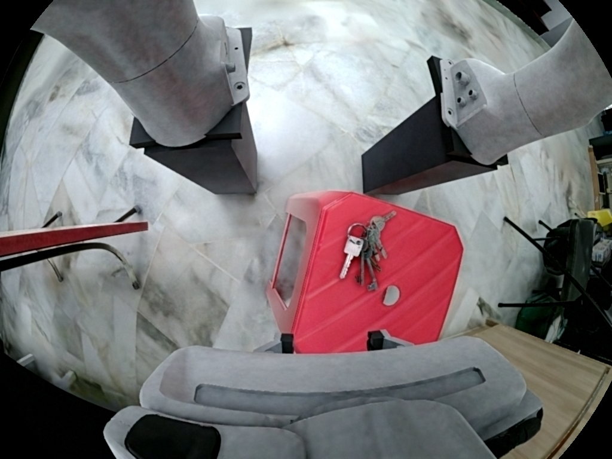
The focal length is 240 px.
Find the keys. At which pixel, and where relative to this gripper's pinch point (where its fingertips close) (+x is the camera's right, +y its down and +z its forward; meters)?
[352, 247], offset (0.044, -0.065, 0.139)

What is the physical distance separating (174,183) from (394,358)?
81.3 centimetres

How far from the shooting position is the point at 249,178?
529mm

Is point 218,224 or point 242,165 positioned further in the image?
point 218,224

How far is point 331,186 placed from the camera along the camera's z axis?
0.779 metres

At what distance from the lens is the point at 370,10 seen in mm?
804

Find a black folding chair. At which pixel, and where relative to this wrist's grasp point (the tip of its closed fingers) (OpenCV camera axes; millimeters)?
(567, 273), offset (1027, 86, 328)

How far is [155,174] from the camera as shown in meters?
0.700

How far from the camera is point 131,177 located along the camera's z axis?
0.686 metres

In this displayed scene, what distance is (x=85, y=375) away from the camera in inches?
24.92

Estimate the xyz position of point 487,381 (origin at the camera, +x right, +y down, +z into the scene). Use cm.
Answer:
(8.9, 7.4, 7.4)

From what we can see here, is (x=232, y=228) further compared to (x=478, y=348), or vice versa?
(x=232, y=228)

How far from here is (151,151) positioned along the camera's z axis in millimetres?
280

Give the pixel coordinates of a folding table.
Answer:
(42,235)

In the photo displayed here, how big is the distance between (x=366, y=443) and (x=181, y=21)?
0.253m

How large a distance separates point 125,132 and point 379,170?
0.946 metres

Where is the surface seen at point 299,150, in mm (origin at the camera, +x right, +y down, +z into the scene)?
(-23, -268, 765)

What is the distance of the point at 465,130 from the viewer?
0.987ft

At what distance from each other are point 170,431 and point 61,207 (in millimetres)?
1205

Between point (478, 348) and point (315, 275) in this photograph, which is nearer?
point (478, 348)
